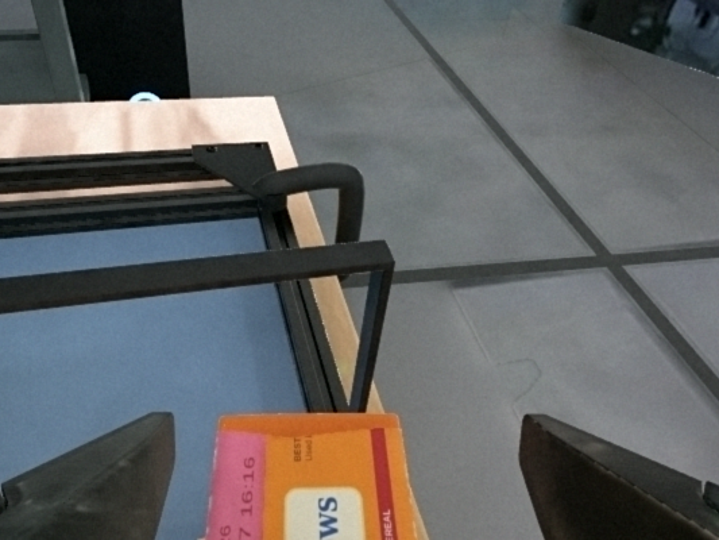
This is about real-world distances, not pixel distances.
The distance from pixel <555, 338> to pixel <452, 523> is 0.55 m.
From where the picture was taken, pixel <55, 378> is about 0.34 m away.
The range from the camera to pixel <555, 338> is 1.44 m.
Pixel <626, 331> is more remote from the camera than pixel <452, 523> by 0.40 m.
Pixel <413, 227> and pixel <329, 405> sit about 1.39 m from each other.
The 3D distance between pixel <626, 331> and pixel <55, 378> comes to 1.42 m.
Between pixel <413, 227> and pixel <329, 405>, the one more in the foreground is pixel <329, 405>.
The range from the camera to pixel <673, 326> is 1.52 m.
